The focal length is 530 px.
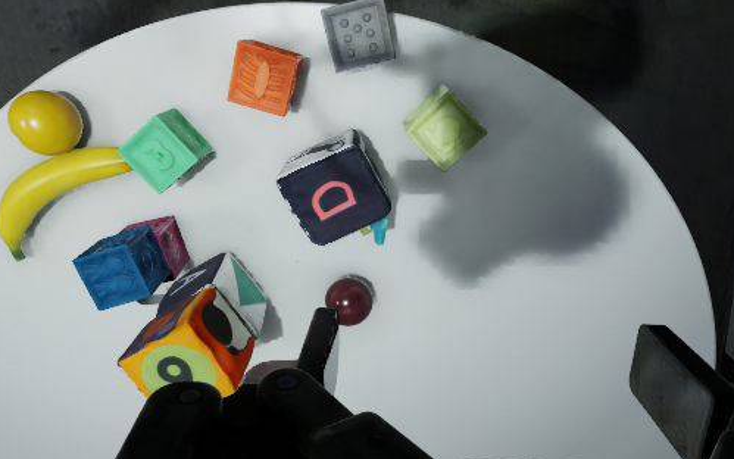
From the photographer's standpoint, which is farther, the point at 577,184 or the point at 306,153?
the point at 577,184

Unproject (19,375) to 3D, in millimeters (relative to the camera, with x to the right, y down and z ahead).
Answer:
(-421, 178, 644)

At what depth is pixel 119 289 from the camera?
0.484 metres

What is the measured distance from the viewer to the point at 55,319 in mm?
616

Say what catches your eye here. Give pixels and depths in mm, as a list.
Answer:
- light green building block (437, 119): 484 mm
- yellow banana (59, 180): 522 mm
- grey building block (347, 37): 457 mm
- blue building block (134, 252): 483 mm
- yellow fruit (49, 121): 488 mm

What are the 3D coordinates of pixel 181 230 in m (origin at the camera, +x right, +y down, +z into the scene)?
(-0.202, 0.001, 0.577)

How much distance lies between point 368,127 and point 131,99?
237 mm

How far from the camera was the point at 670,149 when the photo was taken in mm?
1287

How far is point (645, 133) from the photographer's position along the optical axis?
1273 mm

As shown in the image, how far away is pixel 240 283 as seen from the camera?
0.558 meters

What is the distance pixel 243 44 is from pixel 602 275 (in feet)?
1.482

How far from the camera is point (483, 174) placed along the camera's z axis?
1.820 ft

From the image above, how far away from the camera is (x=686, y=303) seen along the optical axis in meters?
0.610

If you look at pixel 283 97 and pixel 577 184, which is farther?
pixel 577 184

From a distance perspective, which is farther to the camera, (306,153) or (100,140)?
(100,140)

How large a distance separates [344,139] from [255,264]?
0.191 m

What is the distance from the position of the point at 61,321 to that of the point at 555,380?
593mm

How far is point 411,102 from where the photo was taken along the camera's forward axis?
52.8cm
